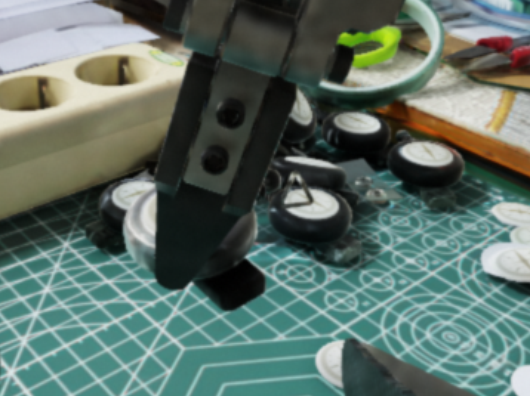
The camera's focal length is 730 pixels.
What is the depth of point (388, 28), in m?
0.412
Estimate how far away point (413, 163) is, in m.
0.319
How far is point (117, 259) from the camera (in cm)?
28.4
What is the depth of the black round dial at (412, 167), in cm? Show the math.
Real span ≈ 3.1 cm
Edge pixels: (387, 158), (456, 183)
Span in the image = √((456 - 387)² + (183 - 158)²) = 73 px
Depth = focal length · real span / span in the image = 730 · 3.1 / 73 = 31.0 cm
